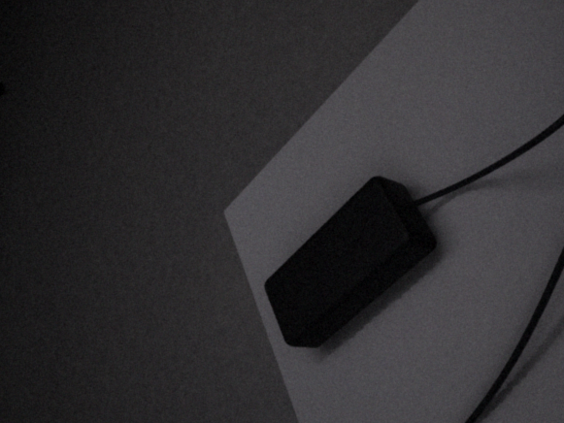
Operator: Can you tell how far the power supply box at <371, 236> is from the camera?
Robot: 0.45 metres.
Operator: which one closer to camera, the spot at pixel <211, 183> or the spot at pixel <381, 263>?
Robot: The spot at pixel <381, 263>.
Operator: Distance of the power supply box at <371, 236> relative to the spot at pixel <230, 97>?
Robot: 1.39 metres.
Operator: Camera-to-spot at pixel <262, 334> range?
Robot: 1.54 metres.
